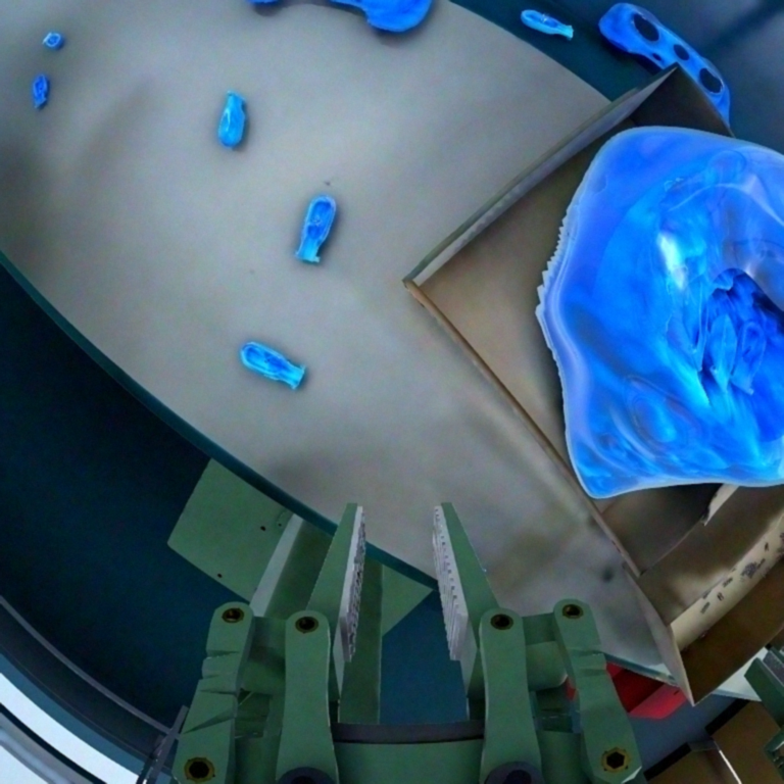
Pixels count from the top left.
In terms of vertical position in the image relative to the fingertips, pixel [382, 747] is further down.
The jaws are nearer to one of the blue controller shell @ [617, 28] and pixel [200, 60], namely pixel [200, 60].
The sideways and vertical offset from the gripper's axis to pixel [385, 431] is 8 mm left and 13 mm up.
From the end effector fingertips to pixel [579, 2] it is 436 mm.
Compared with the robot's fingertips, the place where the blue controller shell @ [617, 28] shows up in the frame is higher.
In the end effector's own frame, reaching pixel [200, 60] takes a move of 156 mm left, 309 mm up and 104 mm forward.
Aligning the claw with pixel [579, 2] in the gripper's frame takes 162 mm right and 390 mm up.
